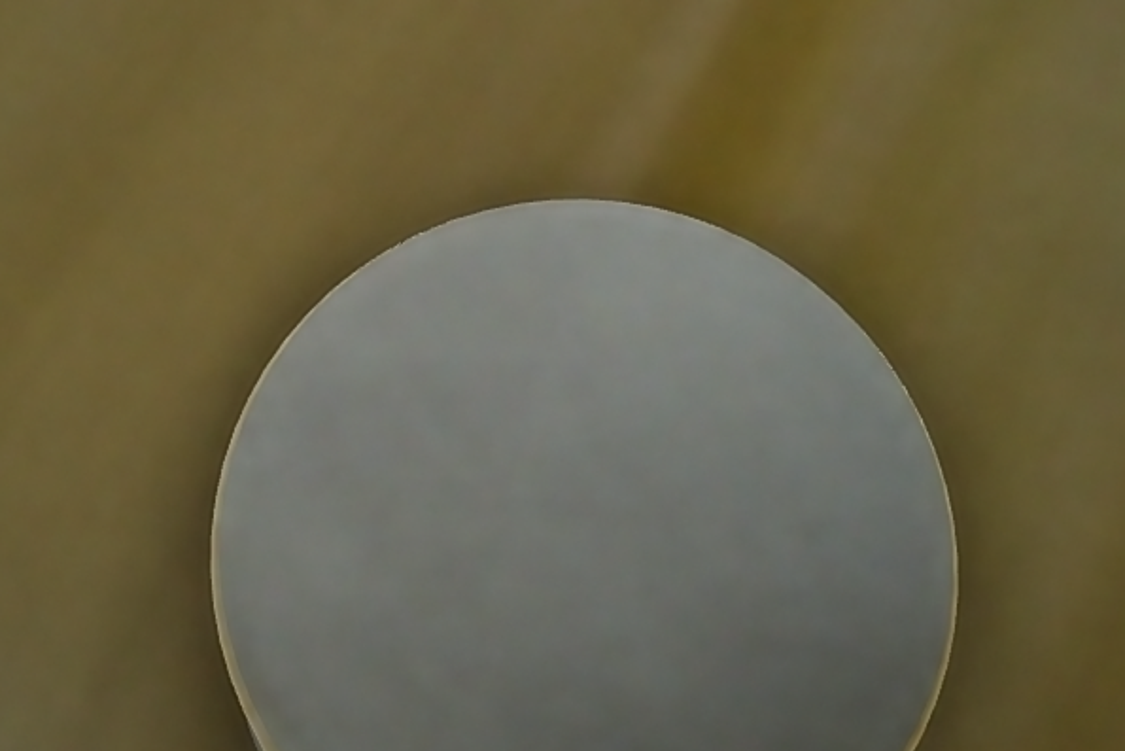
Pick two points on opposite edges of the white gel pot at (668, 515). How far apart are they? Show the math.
Actual size ≈ 3.3 cm
Opposite edges: (211, 561), (956, 561)
Apparent size = 956 - 211 = 745 px
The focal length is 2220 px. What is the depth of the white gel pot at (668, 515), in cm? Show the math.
Distance from the camera = focal length × actual size / apparent size = 2220 × 3.3 / 745 = 9.8 cm
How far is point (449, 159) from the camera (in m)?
0.14
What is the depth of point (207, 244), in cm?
13.4
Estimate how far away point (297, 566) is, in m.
0.10
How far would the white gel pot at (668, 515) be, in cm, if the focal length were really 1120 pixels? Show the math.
Distance from the camera = focal length × actual size / apparent size = 1120 × 3.3 / 745 = 5.0 cm
